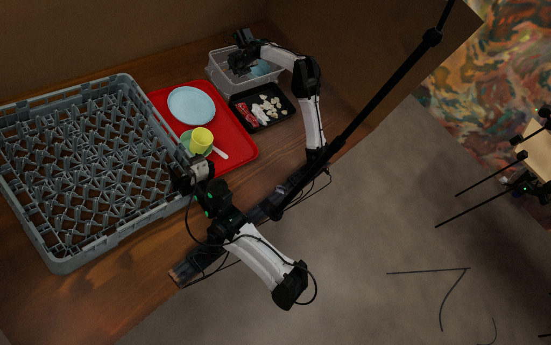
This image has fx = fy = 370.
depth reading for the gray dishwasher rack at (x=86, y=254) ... 1.00 m
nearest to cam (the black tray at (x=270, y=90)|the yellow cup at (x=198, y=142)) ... the yellow cup
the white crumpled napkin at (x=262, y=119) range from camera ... 1.56 m
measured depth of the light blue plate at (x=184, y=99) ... 1.46 m
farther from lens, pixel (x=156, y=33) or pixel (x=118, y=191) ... pixel (x=156, y=33)
